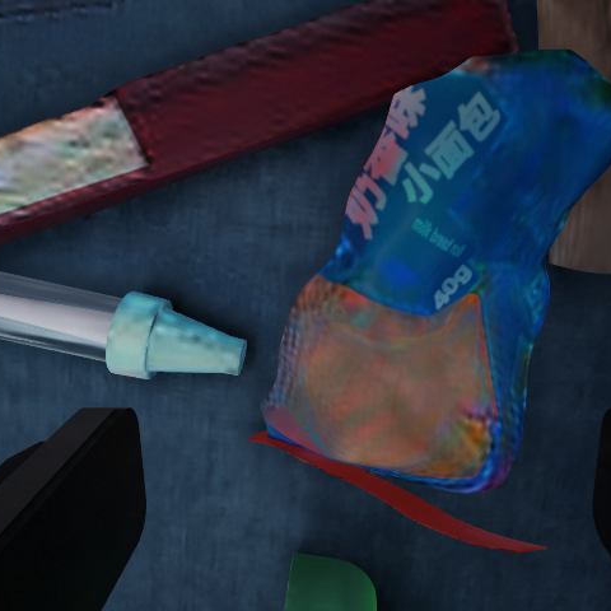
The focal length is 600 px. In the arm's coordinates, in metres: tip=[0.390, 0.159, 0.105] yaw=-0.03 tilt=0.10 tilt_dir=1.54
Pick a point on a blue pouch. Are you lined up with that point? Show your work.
Blue pouch: pixel (438, 391)
Going straight down, the gripper lands at: (361, 353)
Offset right in the image: about 0.022 m
Offset up in the image: about -0.012 m
Image right, in the arm's axes = (cos(yaw), sin(yaw)) = (cos(-0.03), sin(-0.03)) = (1.000, -0.030)
Image up, in the arm's axes = (-sin(yaw), cos(yaw)) = (0.030, 1.000)
Move = offset right * image right + offset up * image up = 0.022 * (1.000, -0.030) + (-0.012) * (0.030, 1.000) = (0.022, -0.013) m
Target = tip + move = (0.390, 0.159) + (0.022, -0.013) = (0.412, 0.146) m
Length of the move = sqrt(0.022^2 + (-0.013)^2) = 0.026 m
Lined up (within 0.02 m)? 0.026 >= 0.02, so no
